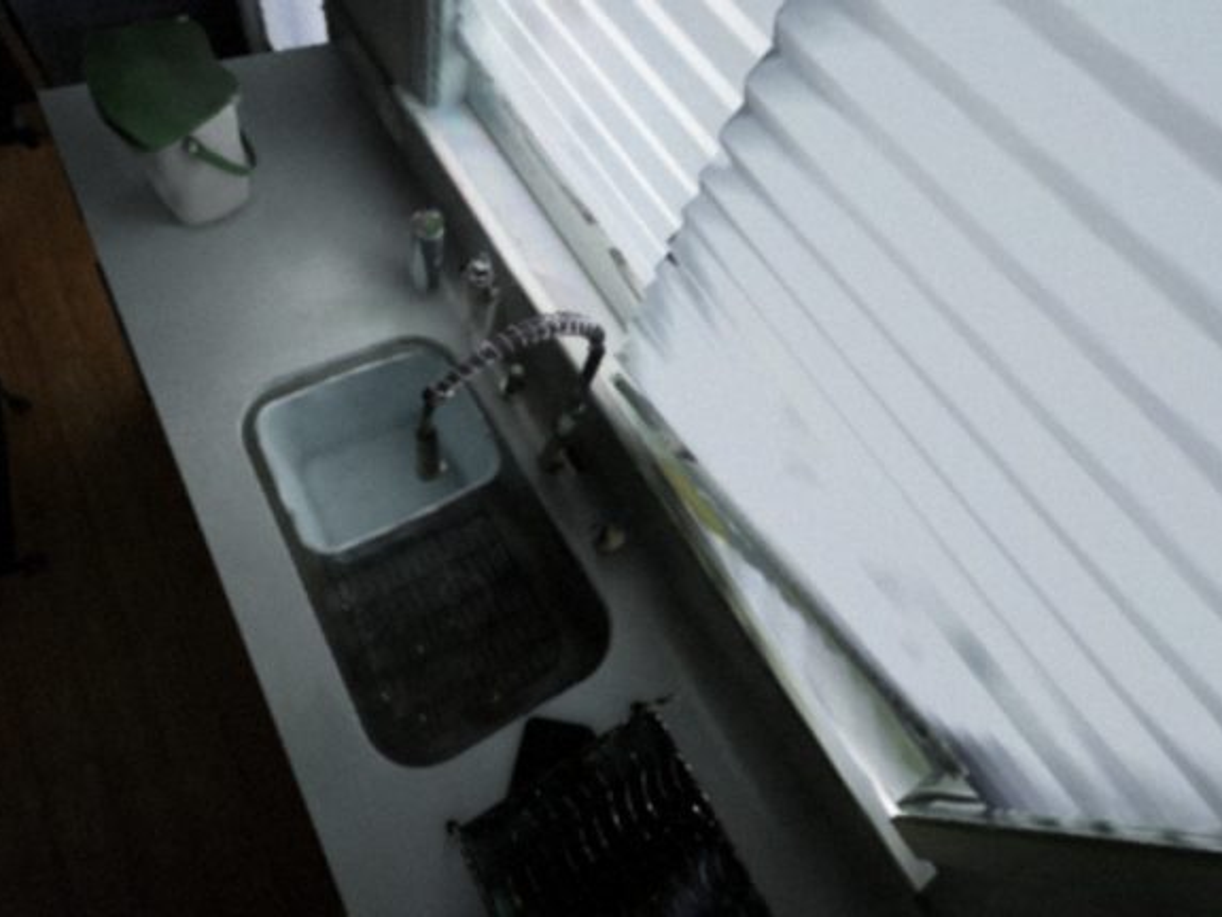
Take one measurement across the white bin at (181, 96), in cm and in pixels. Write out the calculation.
Actual span: about 20.6 cm
Opposite edges: (129, 146), (233, 75)
Apparent span = sqrt((233 - 129)^2 + (146 - 75)^2) = 126 px
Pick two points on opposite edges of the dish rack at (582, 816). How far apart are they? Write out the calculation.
Actual span: about 34.3 cm
Opposite edges: (460, 849), (712, 807)
Apparent span = sqrt((712 - 460)^2 + (849 - 807)^2) = 255 px
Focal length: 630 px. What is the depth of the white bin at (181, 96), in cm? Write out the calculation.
Depth = focal length * actual span / apparent span = 630 * 20.6 / 126 = 103.0 cm
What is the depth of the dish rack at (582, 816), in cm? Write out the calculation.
Depth = focal length * actual span / apparent span = 630 * 34.3 / 255 = 84.7 cm
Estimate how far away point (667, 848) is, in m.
0.84
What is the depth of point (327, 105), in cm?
139.0
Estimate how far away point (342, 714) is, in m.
0.88
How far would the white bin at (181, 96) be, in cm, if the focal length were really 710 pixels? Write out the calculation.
Depth = focal length * actual span / apparent span = 710 * 20.6 / 126 = 116.1 cm
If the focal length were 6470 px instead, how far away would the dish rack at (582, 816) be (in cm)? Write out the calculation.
Depth = focal length * actual span / apparent span = 6470 * 34.3 / 255 = 870.3 cm
